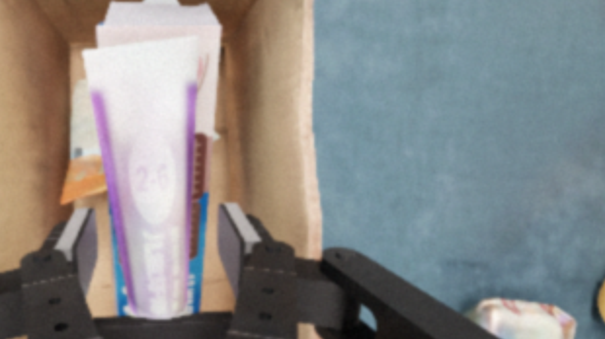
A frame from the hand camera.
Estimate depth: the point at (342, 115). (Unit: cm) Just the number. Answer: 34.2
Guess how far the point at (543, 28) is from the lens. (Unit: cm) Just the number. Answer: 40.6
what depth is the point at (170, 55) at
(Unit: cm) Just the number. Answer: 16.0
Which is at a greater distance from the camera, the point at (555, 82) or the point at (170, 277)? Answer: point at (555, 82)
